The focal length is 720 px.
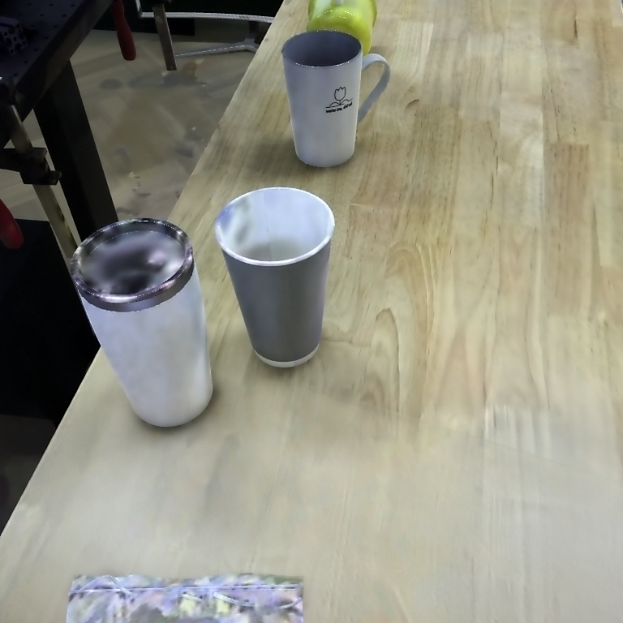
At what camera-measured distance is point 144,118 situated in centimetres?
218.6

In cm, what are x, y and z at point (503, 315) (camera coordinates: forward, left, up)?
(66.0, -17.5, -0.3)

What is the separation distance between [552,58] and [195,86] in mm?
1546

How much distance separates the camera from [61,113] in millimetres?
1009

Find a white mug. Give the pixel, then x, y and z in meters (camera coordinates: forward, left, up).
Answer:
(337, 81), at (0.744, -0.026, 0.236)

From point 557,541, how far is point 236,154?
1.818ft

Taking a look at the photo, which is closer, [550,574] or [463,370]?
[550,574]

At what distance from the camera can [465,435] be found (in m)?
0.573

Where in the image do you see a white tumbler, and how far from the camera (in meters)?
(165,377), 0.535 meters

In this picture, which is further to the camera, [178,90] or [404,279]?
[178,90]

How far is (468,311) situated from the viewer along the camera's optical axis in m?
0.664

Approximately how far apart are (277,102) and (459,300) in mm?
406

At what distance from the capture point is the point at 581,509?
0.526 metres

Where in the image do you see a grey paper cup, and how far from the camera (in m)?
(285, 323), 0.576 m

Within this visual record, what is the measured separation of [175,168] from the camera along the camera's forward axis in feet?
6.574

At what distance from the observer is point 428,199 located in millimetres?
780

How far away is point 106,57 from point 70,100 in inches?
62.31

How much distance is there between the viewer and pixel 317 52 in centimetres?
80.0

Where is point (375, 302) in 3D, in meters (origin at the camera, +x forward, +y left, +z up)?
(0.677, -0.060, 0.008)

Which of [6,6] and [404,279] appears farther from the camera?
[6,6]
